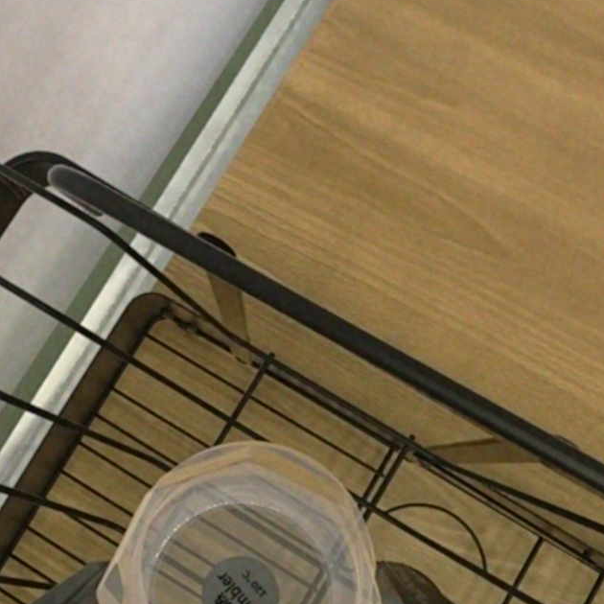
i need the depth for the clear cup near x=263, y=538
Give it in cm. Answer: It's 12.3 cm away.
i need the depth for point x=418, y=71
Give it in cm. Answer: It's 45.7 cm away.
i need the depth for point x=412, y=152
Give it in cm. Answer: It's 44.6 cm away.
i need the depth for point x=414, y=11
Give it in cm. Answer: It's 46.5 cm away.
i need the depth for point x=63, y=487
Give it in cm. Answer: It's 39.5 cm away.
